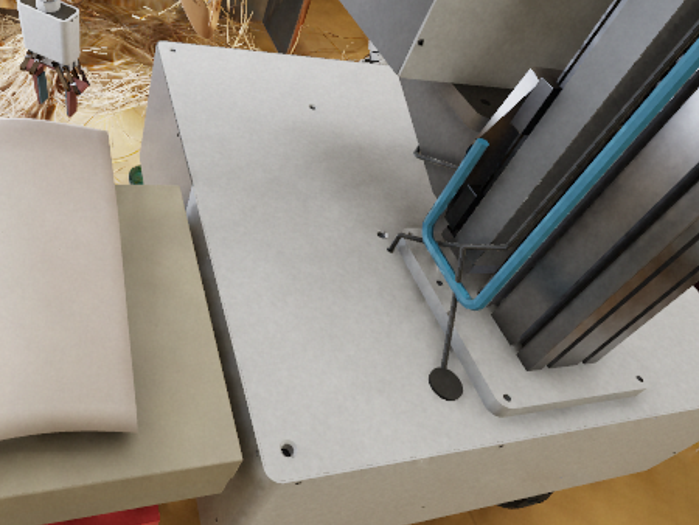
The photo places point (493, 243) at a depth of 48.7 centimetres.
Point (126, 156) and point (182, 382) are 83.3 centimetres apart.
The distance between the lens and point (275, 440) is 39.0 centimetres.
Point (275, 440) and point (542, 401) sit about 22.3 centimetres from each other.
